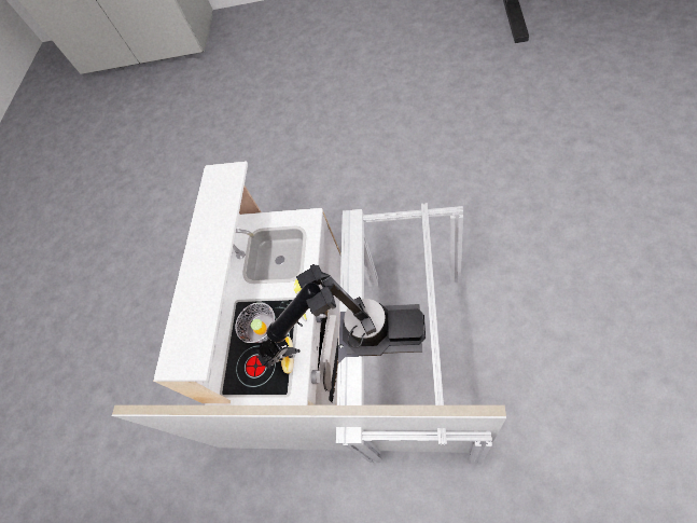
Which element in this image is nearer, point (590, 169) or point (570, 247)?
point (570, 247)

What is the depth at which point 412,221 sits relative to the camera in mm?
2106

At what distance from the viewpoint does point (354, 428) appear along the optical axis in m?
1.235

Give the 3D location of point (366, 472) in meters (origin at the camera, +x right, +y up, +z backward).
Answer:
(0.062, -0.737, -1.669)

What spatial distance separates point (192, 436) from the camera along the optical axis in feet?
5.000

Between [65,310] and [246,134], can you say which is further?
[246,134]

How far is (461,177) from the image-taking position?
2.167 m

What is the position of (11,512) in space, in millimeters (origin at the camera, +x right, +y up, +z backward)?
(-1321, -980, -1834)

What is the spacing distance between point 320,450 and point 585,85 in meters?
2.066

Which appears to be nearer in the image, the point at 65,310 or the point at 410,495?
the point at 410,495

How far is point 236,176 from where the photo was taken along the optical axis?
53.58 inches

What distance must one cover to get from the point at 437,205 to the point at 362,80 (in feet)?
3.138

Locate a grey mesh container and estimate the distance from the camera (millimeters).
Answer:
(269, 317), 1429 millimeters

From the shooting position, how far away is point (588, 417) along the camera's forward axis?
1.622 metres

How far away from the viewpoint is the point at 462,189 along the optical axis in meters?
2.135

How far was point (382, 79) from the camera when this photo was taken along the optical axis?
101.03 inches

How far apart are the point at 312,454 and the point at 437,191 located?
4.053ft

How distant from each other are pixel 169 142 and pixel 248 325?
1.679m
